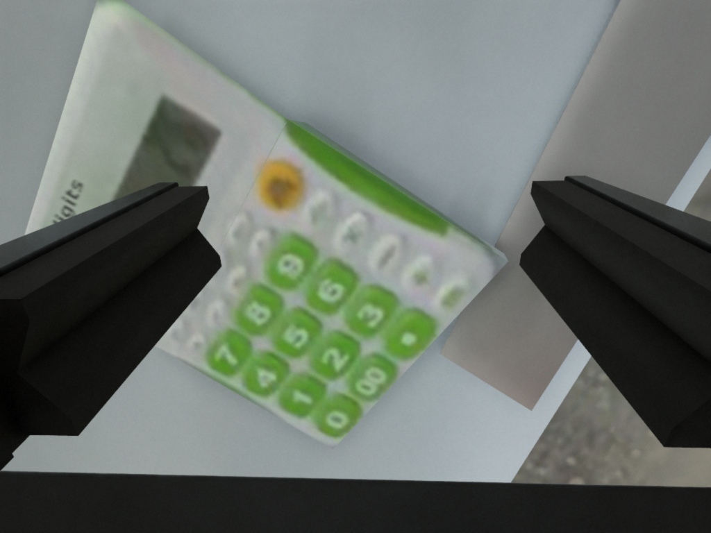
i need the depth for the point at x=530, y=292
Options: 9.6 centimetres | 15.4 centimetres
15.4 centimetres
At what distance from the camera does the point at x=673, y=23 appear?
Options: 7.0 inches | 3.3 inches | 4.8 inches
4.8 inches
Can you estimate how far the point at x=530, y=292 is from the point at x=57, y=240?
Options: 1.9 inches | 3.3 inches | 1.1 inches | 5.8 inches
5.8 inches
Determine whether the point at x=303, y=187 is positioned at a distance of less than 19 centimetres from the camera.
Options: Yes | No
Yes
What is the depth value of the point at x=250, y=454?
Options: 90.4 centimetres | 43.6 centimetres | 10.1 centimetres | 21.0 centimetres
21.0 centimetres
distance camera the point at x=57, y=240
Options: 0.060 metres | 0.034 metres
0.060 metres
